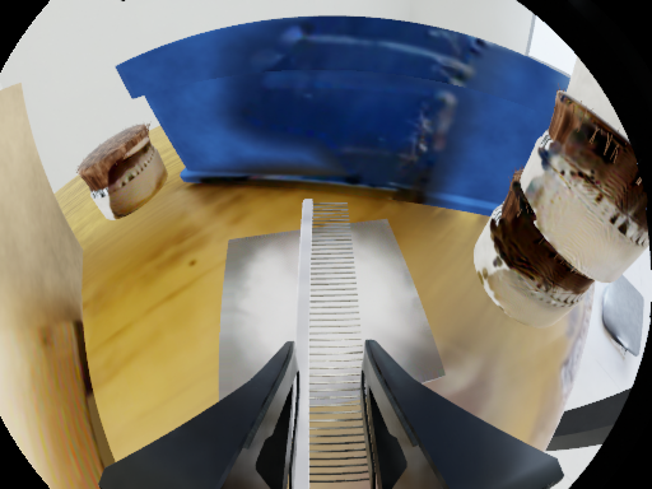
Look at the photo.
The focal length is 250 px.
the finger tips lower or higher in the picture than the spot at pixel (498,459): higher
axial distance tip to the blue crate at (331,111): 4 inches
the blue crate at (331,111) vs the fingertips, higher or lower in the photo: higher
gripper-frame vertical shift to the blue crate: 4 inches up
